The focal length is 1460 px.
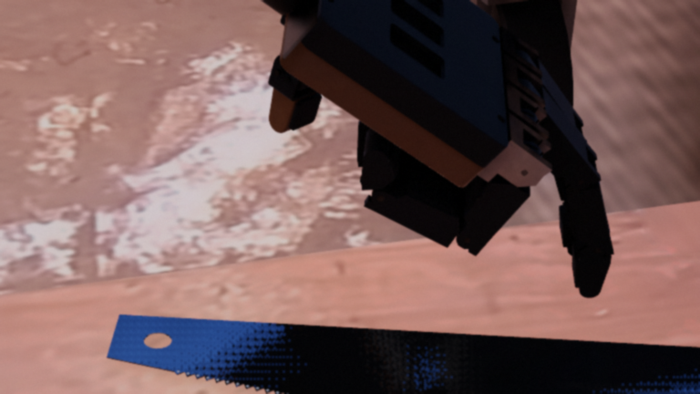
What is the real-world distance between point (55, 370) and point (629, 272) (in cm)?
36.2

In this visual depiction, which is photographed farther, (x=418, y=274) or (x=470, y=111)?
(x=418, y=274)

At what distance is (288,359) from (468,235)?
0.522ft

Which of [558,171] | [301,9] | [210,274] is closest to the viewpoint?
[301,9]

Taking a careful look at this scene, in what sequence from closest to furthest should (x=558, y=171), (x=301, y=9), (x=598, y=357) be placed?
1. (x=301, y=9)
2. (x=558, y=171)
3. (x=598, y=357)

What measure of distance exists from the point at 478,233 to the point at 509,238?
0.623 feet

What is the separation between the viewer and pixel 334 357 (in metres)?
0.863

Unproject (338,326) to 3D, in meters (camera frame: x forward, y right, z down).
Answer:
(0.880, -0.007, 0.078)

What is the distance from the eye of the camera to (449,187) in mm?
770

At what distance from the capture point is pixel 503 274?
92.3 centimetres

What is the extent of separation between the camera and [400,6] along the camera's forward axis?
2.491 ft

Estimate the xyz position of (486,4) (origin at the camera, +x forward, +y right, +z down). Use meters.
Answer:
(1.058, 0.099, -0.140)

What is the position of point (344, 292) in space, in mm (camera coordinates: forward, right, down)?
(913, -3, 60)

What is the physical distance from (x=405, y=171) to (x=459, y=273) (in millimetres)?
172

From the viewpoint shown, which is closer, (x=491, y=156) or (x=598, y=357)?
(x=491, y=156)

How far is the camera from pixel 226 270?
92.6 cm

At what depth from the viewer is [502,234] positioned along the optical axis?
0.950m

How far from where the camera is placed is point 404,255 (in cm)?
93.6

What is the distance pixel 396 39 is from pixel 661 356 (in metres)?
0.268

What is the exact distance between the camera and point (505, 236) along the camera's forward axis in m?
0.948

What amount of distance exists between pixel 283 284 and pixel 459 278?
0.111m

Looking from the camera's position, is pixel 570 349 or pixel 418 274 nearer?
pixel 570 349

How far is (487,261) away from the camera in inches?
36.70
